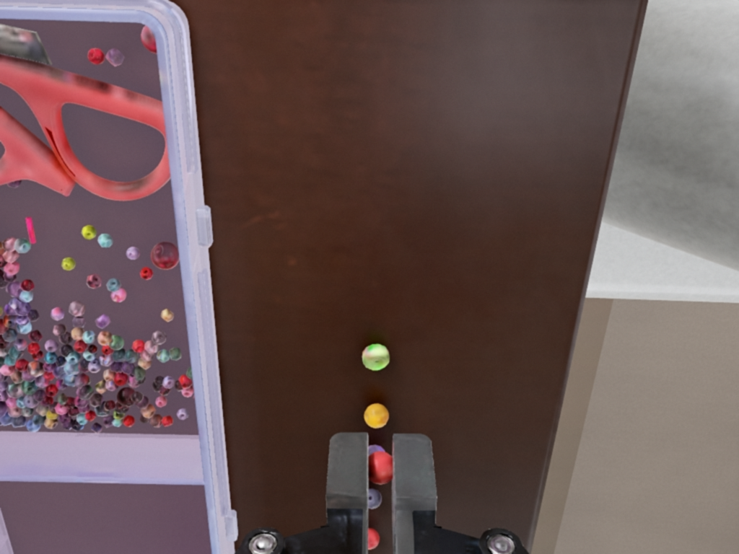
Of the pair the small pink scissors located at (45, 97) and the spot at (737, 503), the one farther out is the spot at (737, 503).
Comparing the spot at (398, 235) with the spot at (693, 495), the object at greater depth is the spot at (693, 495).
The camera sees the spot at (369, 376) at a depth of 185 millimeters.
